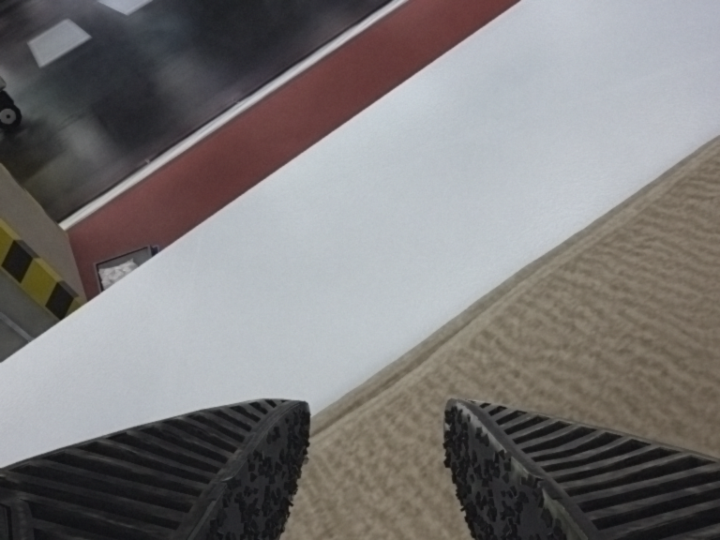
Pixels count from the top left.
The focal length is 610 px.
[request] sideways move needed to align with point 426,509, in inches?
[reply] About 0.9in right, I think.
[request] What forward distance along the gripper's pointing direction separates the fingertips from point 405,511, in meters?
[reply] I'd say 0.117m.
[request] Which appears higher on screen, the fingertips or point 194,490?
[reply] The fingertips are higher in the 2D image.
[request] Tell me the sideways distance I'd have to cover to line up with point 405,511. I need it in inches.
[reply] My estimate is 0.6in right.
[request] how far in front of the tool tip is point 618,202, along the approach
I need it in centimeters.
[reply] That'd be 22.4cm.
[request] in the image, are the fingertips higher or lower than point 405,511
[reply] In the image, the fingertips appear higher than point 405,511.
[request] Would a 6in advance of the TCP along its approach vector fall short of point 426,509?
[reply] No.
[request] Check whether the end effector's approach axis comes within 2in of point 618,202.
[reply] No.
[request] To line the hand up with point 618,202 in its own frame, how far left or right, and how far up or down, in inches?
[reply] Go 5.3in right and 1.2in up.
